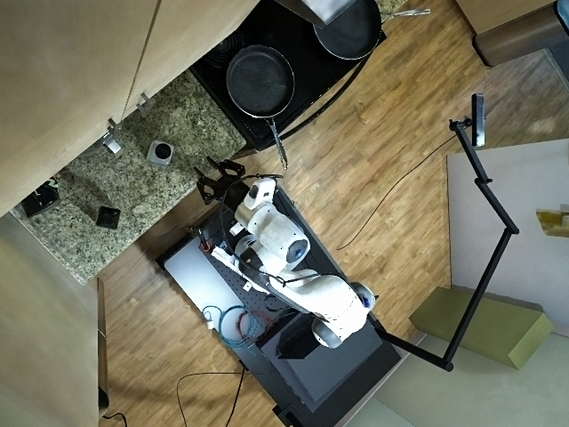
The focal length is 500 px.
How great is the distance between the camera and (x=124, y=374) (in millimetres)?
2720

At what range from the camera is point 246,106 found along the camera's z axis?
191.5cm

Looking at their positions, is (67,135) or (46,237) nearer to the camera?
(67,135)

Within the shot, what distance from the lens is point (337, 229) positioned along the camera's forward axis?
10.391 feet

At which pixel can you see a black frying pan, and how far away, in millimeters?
(267, 75), 1941 millimeters

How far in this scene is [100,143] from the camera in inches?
62.43

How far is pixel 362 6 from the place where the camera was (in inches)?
82.09

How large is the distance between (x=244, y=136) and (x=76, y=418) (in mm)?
1412

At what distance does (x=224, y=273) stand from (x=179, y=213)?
854 mm

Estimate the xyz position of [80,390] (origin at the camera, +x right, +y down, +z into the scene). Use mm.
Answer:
(-340, 294, 815)

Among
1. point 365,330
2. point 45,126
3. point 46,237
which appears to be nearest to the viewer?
point 45,126

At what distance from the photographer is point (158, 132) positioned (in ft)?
6.103

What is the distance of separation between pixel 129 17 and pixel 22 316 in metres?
0.619

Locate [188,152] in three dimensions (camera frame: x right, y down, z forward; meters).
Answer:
(-0.372, -0.235, 1.902)

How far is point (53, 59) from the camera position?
1.356 feet

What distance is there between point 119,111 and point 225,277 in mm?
1130

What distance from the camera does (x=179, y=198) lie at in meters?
1.895

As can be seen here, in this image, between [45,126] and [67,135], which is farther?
[67,135]
